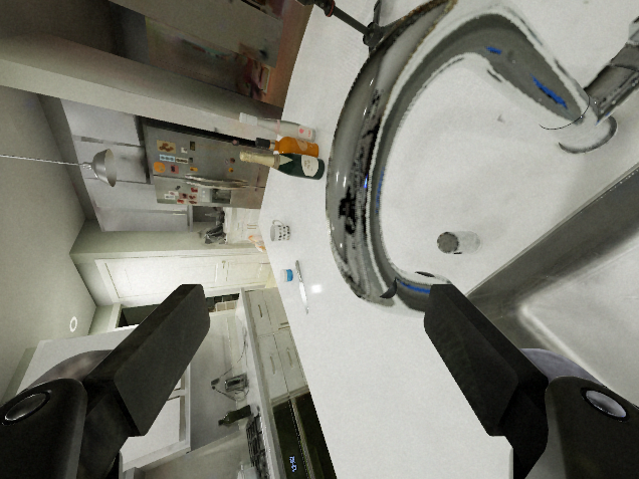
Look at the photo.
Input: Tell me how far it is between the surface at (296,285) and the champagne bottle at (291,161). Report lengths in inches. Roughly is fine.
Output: 24
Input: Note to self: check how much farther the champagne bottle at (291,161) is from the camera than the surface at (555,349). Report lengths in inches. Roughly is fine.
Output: 12
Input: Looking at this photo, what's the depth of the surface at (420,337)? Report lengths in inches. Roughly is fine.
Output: 20
